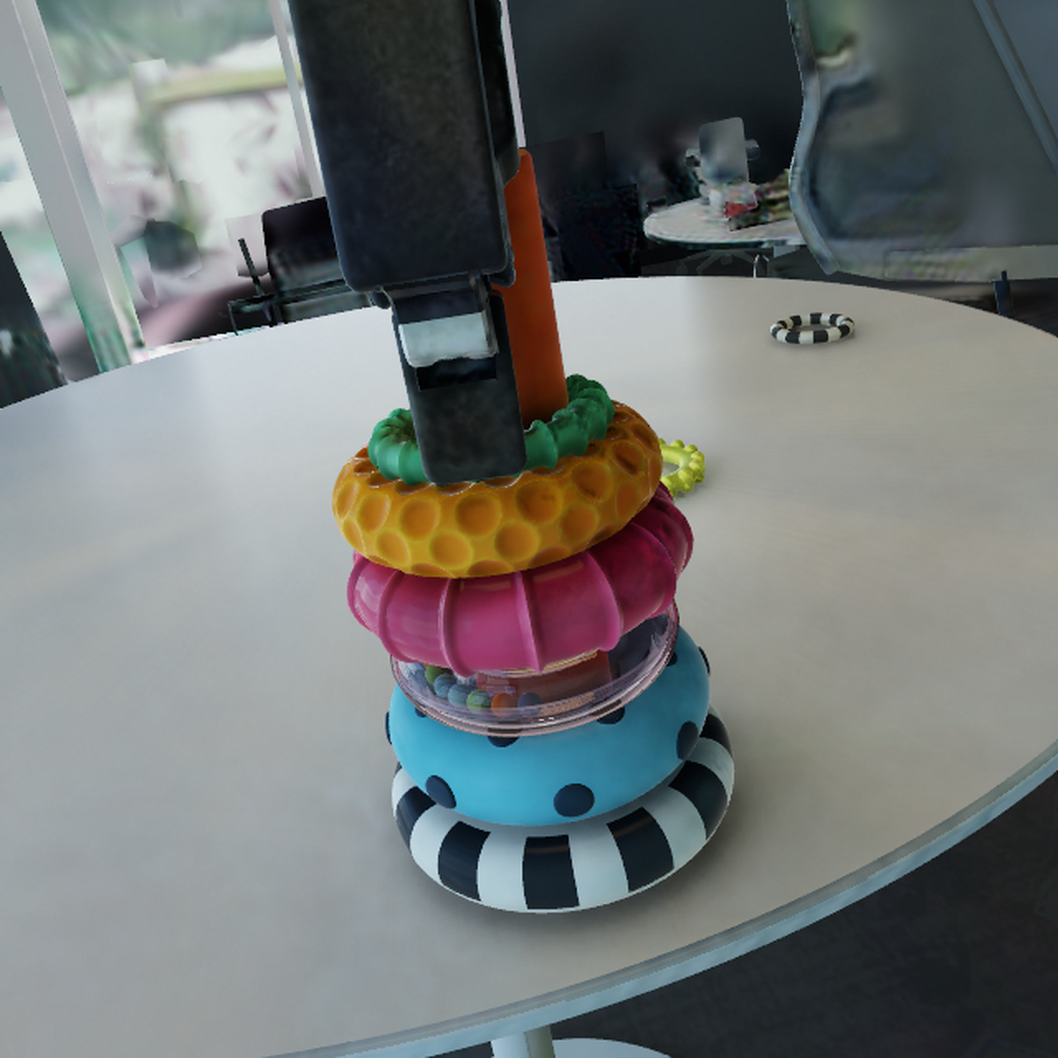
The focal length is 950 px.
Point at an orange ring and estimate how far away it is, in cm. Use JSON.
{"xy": [529, 516], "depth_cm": 21.7}
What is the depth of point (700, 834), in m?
0.263
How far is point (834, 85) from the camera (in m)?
1.324
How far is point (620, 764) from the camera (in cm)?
24.8
